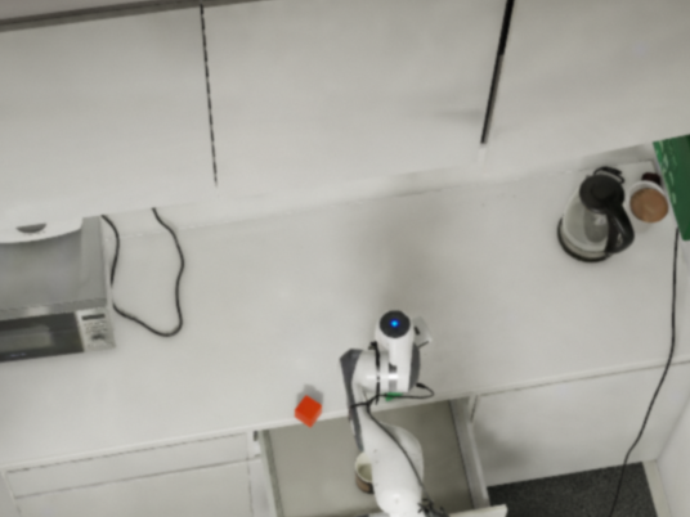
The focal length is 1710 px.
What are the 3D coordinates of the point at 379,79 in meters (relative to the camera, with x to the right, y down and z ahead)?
(0.069, -0.364, 3.454)

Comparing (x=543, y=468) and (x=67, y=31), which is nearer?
(x=67, y=31)

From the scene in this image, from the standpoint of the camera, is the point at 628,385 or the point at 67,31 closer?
the point at 67,31

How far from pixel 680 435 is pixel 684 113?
1.259 m

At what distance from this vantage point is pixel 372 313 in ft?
14.319

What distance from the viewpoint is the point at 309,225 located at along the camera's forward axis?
176.25 inches

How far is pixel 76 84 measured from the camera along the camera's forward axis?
10.782 feet

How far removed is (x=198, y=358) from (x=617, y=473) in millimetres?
1505

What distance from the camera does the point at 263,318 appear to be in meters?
4.350

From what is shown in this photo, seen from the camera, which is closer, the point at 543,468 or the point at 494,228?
the point at 494,228

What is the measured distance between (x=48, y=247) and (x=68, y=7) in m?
1.133

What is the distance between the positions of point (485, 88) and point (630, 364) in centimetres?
107.3

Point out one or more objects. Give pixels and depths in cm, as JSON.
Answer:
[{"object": "clear glass kettle", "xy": [595, 202], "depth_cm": 426.2}, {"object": "wall cabinet door", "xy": [27, 113], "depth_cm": 334.6}]

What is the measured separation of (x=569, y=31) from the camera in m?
3.369

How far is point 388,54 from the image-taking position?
338.1 cm

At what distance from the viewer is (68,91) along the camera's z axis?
3.305m

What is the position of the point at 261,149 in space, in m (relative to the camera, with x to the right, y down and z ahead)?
(-0.176, -0.231, 3.618)

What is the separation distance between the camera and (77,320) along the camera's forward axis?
4.115 m
